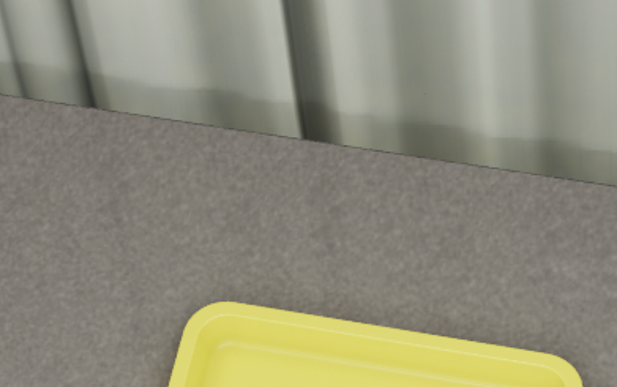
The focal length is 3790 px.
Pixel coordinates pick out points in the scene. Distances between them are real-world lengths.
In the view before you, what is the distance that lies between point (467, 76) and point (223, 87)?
0.936 ft

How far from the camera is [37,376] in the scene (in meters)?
3.765

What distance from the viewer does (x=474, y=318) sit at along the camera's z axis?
3.763 meters

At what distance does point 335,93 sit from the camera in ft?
12.915

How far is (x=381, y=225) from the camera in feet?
12.554

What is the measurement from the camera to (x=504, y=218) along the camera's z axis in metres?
3.820

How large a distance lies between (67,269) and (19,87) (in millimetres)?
318

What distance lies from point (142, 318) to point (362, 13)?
37.5cm

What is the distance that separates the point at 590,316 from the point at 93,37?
61.0cm

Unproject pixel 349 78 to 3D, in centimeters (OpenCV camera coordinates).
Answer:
(4.2, -11.8, 389.7)

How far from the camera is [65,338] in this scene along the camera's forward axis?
12.418 ft

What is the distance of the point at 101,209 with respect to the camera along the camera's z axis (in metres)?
3.860

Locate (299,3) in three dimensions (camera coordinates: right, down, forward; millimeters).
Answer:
(-10, -191, 3822)

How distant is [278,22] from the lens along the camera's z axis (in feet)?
12.614

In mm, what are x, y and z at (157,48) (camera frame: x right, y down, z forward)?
(-157, -151, 3929)

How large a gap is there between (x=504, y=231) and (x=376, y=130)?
0.233 metres

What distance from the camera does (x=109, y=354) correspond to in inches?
148.50

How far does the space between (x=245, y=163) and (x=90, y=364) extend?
27.4cm
